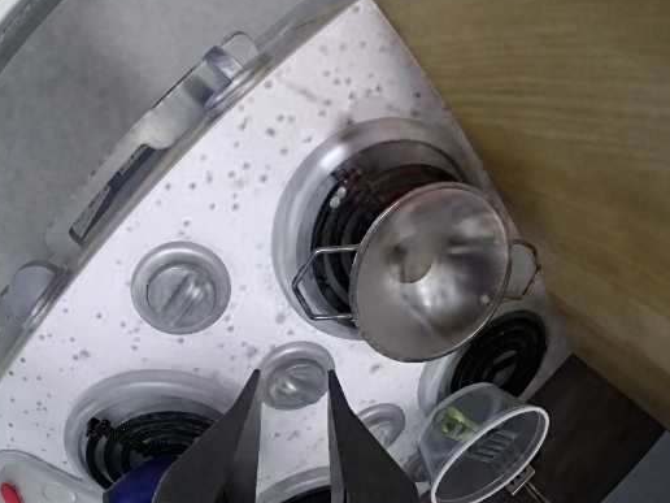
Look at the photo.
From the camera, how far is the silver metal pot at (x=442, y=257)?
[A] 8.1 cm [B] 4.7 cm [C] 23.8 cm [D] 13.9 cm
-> C
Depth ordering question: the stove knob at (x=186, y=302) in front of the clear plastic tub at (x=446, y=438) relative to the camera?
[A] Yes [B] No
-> A
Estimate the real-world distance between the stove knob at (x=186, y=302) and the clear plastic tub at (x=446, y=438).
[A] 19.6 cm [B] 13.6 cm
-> A
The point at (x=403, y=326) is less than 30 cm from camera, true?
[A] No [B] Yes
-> B
